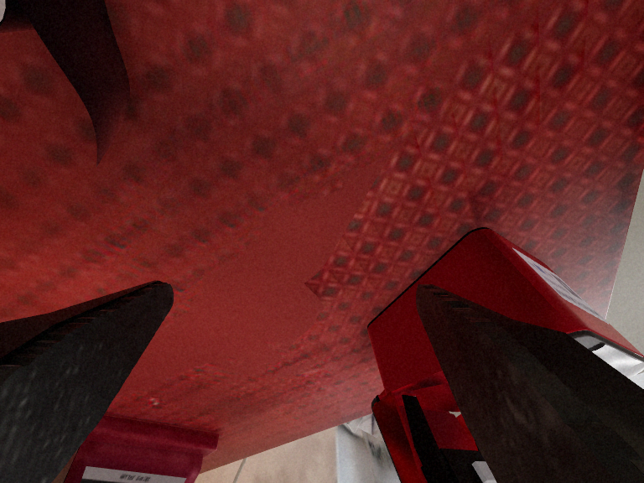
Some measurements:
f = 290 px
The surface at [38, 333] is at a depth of 4.6 cm.
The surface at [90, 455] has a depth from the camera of 32.8 cm.
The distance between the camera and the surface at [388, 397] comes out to 24.1 cm.
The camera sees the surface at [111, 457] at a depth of 33.9 cm.
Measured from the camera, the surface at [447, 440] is 26.1 cm away.
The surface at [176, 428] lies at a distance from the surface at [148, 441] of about 3.5 cm.
